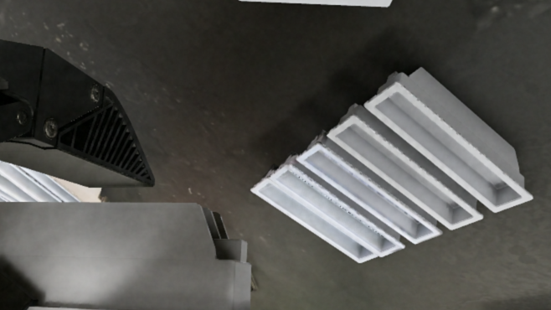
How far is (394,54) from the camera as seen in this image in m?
0.360

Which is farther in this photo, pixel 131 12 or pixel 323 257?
pixel 323 257

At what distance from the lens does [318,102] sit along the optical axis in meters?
0.421

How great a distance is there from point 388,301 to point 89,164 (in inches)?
21.44

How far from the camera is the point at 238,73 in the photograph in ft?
1.409

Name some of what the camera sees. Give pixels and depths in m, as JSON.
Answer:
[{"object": "narrow white container", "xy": [289, 204], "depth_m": 0.489}]

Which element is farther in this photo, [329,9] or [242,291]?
[329,9]

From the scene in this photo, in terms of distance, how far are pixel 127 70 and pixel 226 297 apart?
0.355 m

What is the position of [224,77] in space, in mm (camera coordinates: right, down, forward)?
(-44, -66, 439)

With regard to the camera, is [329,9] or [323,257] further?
[323,257]

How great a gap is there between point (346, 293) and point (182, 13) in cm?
41.6

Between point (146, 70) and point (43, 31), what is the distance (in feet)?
0.341

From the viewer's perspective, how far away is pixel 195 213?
17.8cm

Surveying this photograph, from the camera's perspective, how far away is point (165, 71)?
0.461 metres

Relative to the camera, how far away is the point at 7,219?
0.192 m

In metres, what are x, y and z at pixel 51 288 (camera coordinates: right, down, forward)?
(-0.078, 0.046, 0.181)

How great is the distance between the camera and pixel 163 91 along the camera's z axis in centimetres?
48.3

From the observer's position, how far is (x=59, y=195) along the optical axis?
63.1 cm
